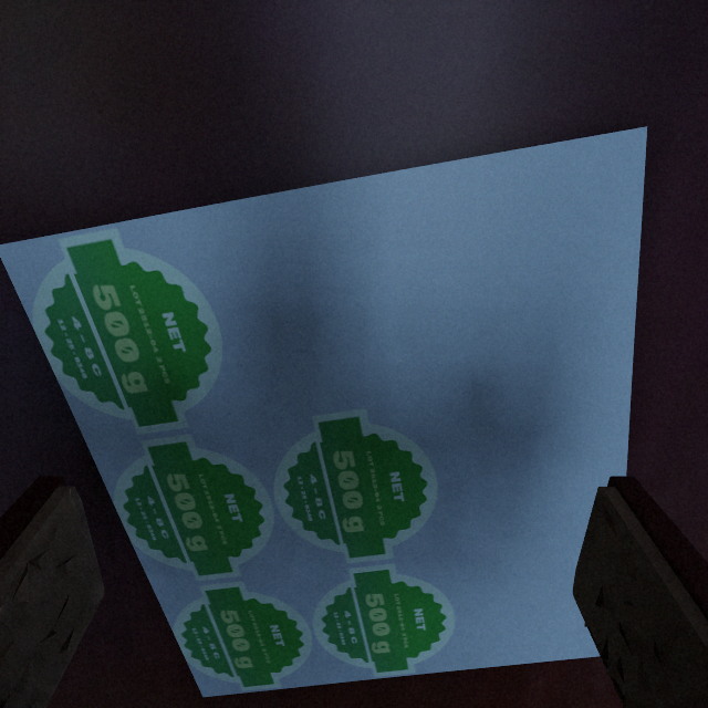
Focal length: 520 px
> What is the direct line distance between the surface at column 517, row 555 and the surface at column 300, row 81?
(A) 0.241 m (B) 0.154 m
(B) 0.154 m
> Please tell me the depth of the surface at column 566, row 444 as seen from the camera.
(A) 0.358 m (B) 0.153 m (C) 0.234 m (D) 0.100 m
(B) 0.153 m
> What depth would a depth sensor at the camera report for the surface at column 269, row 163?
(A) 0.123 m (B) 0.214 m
(A) 0.123 m
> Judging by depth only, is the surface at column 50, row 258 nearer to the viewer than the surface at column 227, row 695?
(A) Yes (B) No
(A) Yes
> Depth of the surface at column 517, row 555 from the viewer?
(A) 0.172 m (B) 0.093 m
(A) 0.172 m
